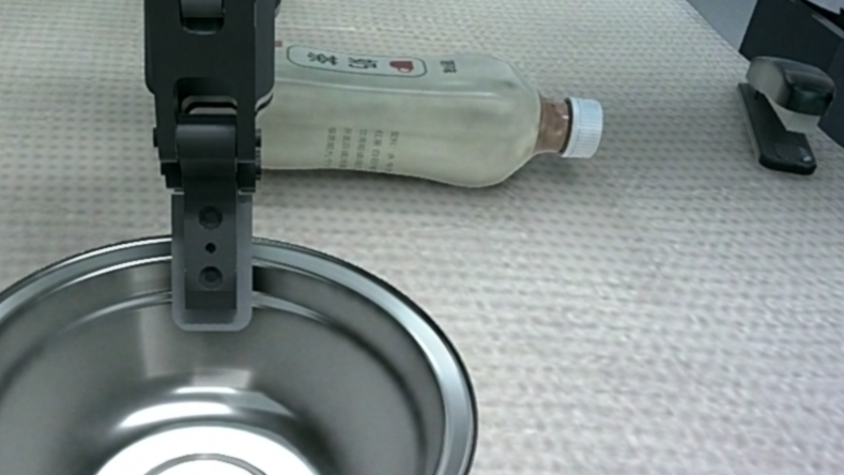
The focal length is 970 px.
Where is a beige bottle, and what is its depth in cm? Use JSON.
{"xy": [408, 126], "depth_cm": 49.2}
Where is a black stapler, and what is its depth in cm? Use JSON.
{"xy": [778, 98], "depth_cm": 55.6}
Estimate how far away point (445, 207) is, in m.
0.499
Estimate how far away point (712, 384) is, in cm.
39.7
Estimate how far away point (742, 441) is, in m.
0.370
